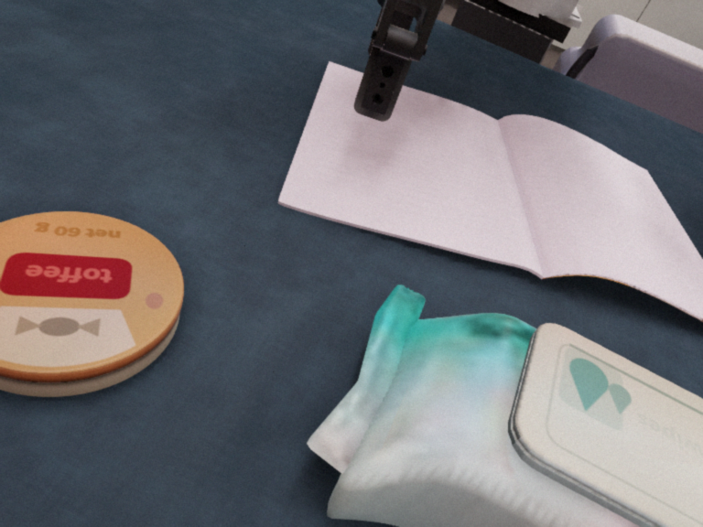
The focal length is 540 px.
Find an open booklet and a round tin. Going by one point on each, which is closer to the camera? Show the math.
Open booklet: at (541, 193), depth: about 35.8 cm
Round tin: at (106, 314), depth: about 18.7 cm
Depths: 18.7 < 35.8
Closer to the camera: round tin
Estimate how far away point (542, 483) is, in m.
0.15
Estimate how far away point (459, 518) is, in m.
0.16
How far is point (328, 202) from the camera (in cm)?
29.7
